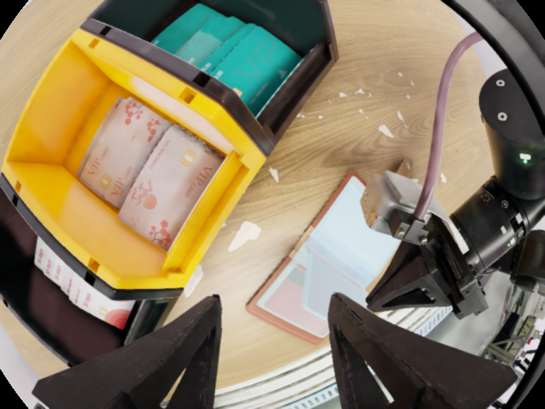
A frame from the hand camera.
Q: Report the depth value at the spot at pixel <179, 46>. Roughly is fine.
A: 6 in
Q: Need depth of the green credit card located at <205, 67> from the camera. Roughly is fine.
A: 6 in
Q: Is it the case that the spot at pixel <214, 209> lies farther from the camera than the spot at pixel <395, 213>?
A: Yes
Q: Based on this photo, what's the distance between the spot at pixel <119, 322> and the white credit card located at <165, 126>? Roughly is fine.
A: 8 in
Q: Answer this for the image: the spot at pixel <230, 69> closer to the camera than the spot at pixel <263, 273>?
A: Yes
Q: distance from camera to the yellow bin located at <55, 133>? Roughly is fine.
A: 5 in
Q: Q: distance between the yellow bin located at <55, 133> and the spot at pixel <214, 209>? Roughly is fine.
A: 6 in
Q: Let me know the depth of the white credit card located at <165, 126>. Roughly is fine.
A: 6 in
